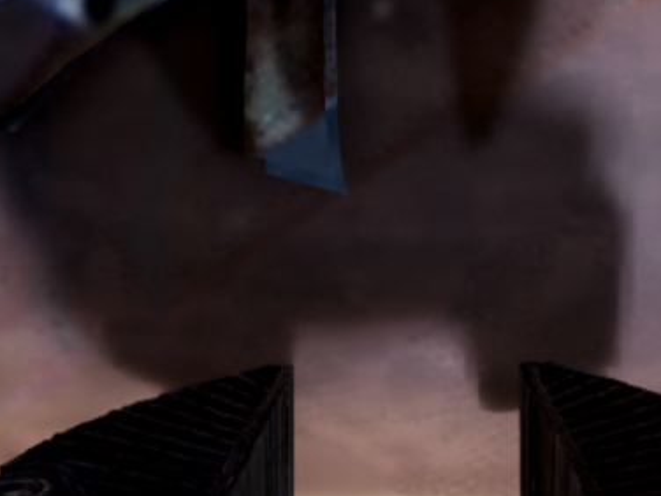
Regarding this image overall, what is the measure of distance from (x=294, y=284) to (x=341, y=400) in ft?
0.078

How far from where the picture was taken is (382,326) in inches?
6.51

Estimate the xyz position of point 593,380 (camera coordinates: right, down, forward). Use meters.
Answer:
(0.036, 0.018, 0.124)

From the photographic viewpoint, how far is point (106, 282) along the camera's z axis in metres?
0.166

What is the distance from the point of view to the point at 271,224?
16.2 cm

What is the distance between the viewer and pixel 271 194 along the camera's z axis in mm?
160

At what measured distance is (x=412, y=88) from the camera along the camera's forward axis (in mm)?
154

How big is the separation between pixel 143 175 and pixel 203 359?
3.4 centimetres

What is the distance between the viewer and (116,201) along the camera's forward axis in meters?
0.162

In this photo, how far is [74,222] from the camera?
0.164 m

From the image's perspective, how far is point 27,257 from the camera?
166 millimetres

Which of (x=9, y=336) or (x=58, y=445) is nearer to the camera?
(x=58, y=445)

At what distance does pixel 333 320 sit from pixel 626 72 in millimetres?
64

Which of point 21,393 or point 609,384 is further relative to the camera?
point 21,393

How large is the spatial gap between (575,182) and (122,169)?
76mm

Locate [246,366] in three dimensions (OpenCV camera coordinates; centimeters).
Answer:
(-1.5, 2.2, 16.9)
